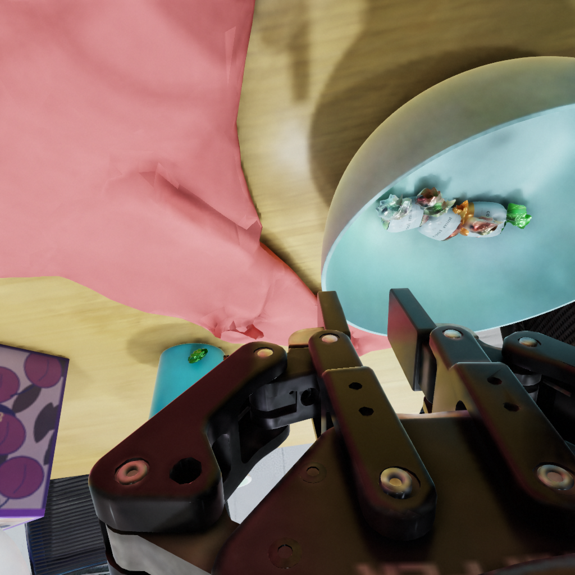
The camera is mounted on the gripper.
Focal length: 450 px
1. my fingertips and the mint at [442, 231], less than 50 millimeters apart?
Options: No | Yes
No
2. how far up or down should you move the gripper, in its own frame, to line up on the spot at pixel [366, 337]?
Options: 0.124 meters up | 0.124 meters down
0.124 meters down
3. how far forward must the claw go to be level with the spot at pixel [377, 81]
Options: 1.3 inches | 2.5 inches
2.5 inches
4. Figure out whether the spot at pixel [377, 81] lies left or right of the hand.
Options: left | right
right
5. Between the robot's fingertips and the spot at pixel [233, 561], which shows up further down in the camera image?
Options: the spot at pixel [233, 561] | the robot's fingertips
the spot at pixel [233, 561]
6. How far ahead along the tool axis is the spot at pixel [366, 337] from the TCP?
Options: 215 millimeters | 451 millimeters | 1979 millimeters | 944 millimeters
215 millimeters
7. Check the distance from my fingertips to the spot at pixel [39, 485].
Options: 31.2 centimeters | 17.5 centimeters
31.2 centimeters
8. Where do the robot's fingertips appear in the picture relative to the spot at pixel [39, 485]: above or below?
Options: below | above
above
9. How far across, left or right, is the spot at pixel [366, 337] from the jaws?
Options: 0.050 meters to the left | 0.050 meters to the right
0.050 meters to the right
